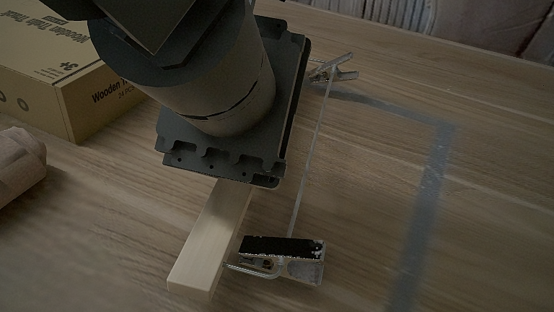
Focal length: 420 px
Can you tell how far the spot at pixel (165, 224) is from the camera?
33.0 cm
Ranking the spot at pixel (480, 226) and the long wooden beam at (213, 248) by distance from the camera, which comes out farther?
The spot at pixel (480, 226)
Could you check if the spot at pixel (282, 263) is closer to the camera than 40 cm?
Yes
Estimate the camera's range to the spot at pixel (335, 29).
65.6 cm
